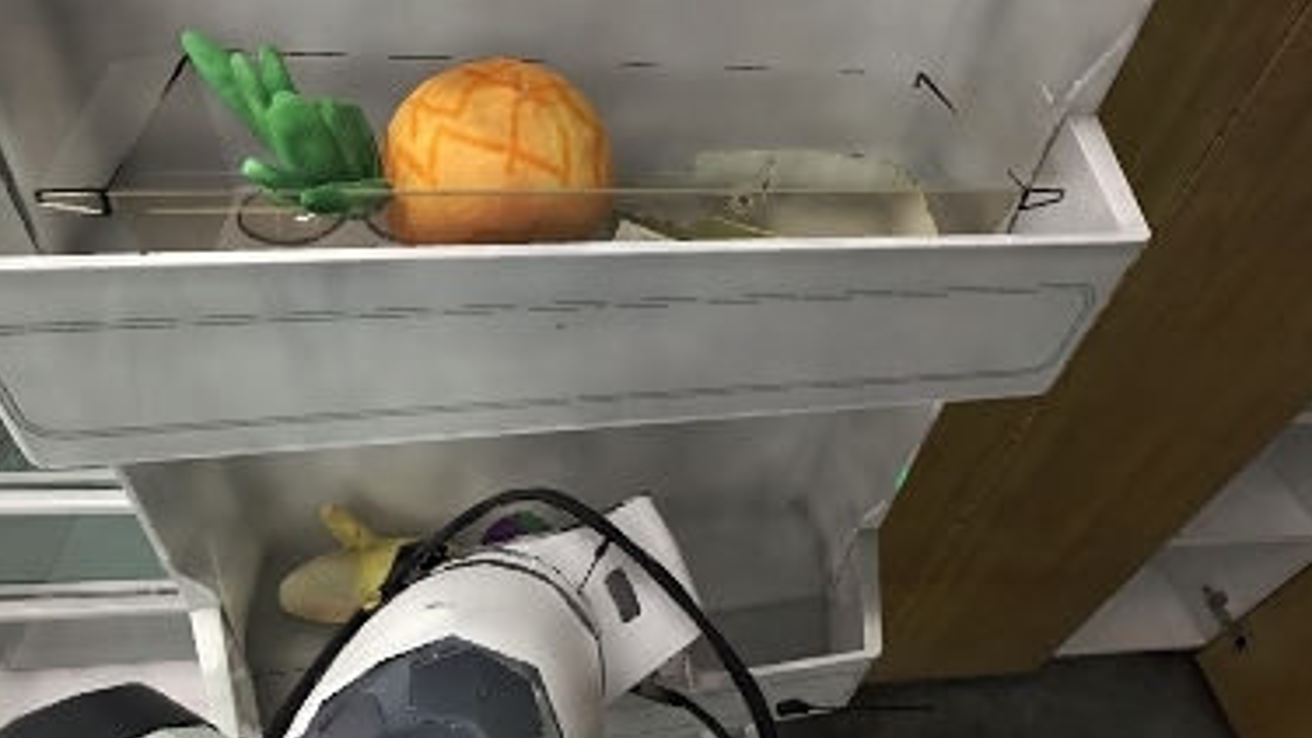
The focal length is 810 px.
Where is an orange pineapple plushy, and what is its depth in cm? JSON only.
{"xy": [460, 120], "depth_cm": 27.7}
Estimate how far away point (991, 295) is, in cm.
29.8
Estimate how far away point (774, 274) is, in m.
0.27
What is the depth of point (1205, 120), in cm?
62.6
